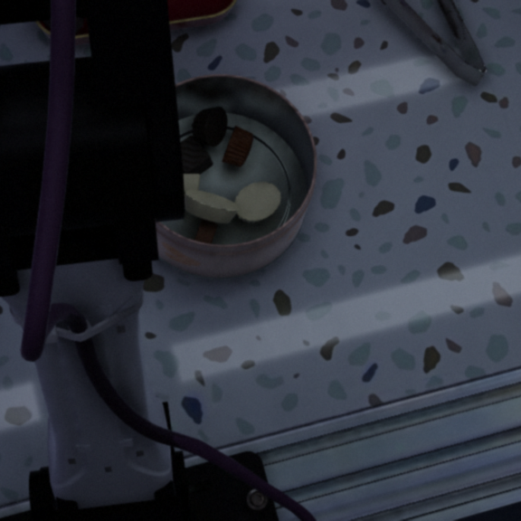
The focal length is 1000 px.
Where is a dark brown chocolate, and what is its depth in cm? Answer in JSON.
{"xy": [211, 131], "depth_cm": 75.0}
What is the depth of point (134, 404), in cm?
45.7
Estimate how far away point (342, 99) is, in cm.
79.1
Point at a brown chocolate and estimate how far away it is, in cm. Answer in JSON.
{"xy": [238, 157], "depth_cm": 74.6}
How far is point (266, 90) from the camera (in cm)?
72.7
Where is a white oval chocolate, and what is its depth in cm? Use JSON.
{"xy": [197, 203], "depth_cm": 71.1}
